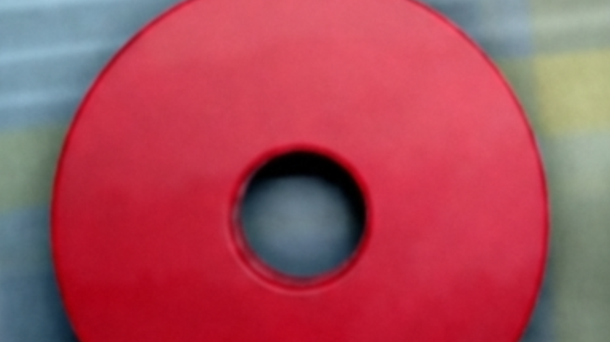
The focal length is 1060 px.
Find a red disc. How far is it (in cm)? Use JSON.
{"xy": [403, 104], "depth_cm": 9.3}
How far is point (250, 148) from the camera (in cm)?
9.3
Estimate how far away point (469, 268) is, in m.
0.092
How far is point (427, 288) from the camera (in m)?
0.092
